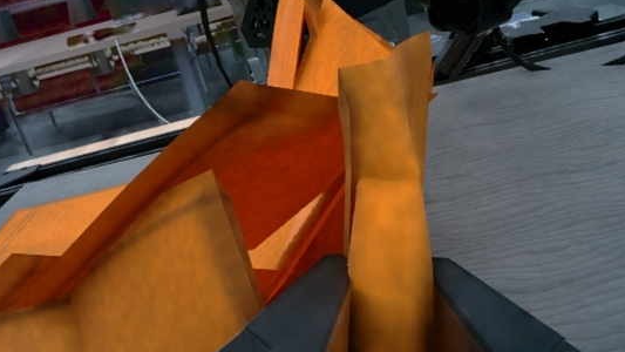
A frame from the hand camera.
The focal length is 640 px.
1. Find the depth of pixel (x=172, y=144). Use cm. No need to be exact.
roughly 11 cm
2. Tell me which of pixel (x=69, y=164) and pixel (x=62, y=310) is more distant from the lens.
pixel (x=69, y=164)
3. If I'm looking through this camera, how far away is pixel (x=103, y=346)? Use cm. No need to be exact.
roughly 13 cm
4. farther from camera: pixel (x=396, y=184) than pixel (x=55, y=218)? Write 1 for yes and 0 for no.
0
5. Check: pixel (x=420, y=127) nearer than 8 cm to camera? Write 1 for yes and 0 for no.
0
